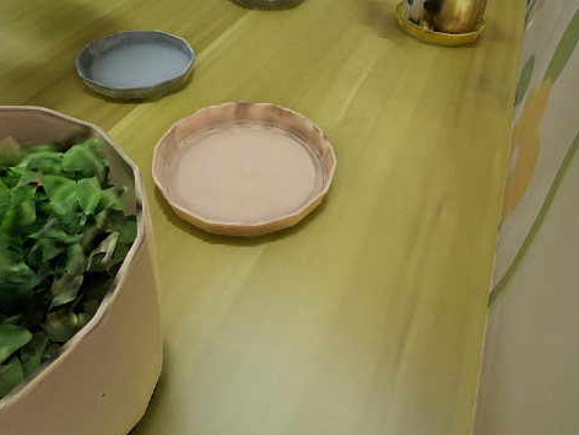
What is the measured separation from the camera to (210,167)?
1.083 ft

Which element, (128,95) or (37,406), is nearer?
(37,406)

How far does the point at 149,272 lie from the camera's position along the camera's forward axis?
14.6cm

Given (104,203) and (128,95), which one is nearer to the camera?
(104,203)

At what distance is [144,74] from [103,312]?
13.74 inches

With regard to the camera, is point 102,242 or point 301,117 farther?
point 301,117

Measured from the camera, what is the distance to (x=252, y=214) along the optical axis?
30.2 cm

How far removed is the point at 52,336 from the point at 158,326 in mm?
52

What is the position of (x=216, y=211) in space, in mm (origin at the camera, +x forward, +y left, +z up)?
(302, 53, 4)

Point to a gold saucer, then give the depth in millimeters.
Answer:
(460,38), 475 millimeters

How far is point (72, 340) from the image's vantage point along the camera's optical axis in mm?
112

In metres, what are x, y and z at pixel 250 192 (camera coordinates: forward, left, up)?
(0.315, 0.030, 0.019)

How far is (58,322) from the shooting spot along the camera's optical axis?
0.14m

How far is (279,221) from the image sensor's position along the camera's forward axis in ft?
0.92

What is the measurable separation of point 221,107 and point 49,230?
252 mm

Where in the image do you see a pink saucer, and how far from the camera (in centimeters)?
(265,188), 31.8 centimeters

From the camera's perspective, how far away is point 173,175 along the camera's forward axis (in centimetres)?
32.5

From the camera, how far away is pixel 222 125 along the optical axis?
366mm

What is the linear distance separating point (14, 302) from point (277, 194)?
0.20 metres

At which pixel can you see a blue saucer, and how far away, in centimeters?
(103,69), 41.3 centimeters
